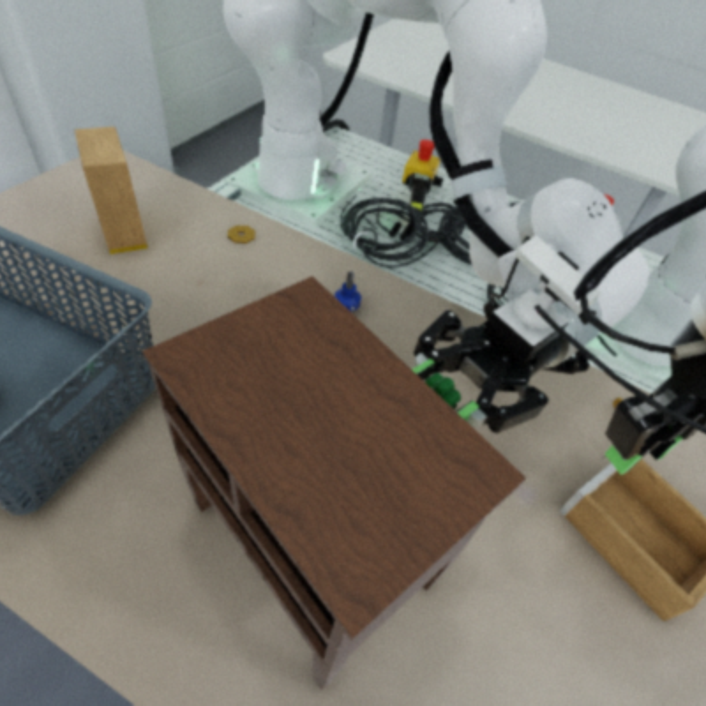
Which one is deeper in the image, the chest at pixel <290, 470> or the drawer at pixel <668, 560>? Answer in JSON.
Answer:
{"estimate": "drawer"}
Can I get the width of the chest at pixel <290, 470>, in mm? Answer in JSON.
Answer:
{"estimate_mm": 255}
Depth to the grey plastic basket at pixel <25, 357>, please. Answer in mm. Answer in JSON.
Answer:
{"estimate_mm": 613}
